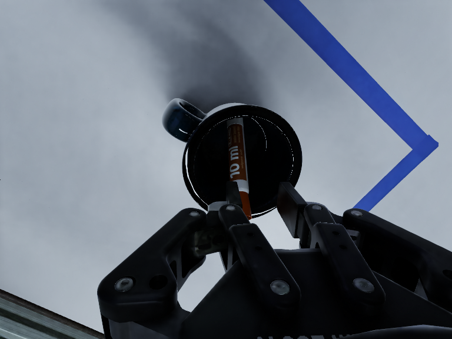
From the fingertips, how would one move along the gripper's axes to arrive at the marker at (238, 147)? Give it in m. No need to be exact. 0.01 m left, then 0.02 m up, then 0.07 m forward
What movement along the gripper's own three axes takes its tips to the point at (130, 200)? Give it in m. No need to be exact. 0.14 m left, then 0.07 m down, then 0.13 m forward
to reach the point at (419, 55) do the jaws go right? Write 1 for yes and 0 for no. 1
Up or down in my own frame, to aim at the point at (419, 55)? up
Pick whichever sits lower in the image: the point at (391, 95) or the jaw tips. the jaw tips
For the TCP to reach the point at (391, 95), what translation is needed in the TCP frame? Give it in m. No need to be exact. 0.18 m right, then 0.06 m up, then 0.13 m forward
